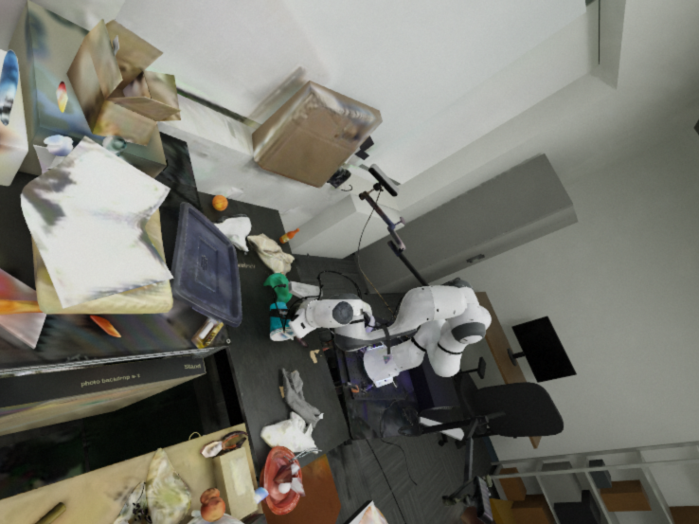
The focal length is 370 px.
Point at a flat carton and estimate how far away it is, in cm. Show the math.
Position in the image: (303, 134)
Edge pixels: (275, 173), (346, 96)
Size in the image = √((346 − 275)² + (173 − 96)²) = 105 px
Physical size ≈ 49.8 cm
Depth = focal length × physical size / size in the image = 370 × 49.8 / 105 = 175.5 cm
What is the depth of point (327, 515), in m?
2.19
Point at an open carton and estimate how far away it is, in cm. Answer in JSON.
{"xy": [127, 57], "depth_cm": 90.9}
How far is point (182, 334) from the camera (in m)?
1.02
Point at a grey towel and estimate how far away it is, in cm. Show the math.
Position in the image: (289, 381)
Edge pixels: (281, 369), (315, 426)
Size in the image = √((315 − 281)² + (426 − 369)²) = 66 px
Physical size ≈ 23.6 cm
Depth = focal length × physical size / size in the image = 370 × 23.6 / 66 = 132.3 cm
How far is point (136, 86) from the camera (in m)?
0.97
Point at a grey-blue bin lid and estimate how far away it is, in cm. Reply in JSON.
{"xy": [192, 262], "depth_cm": 108.8}
